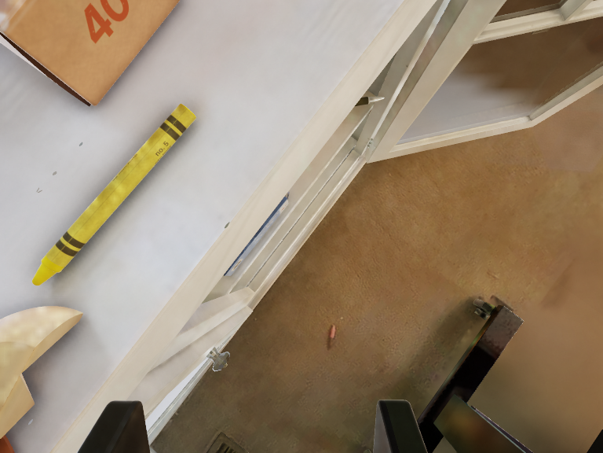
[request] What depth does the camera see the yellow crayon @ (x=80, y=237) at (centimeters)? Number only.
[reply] 15.5
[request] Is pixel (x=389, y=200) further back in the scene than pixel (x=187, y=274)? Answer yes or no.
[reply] Yes
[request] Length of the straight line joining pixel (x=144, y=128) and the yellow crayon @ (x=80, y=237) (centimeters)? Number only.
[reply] 5.0
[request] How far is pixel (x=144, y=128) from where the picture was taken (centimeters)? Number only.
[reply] 16.7
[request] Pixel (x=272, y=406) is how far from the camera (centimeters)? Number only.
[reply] 119.7
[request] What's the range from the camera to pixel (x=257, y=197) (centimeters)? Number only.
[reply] 16.9
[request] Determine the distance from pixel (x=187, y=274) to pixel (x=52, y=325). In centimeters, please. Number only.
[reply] 4.9
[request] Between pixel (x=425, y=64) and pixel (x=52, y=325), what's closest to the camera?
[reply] pixel (x=52, y=325)
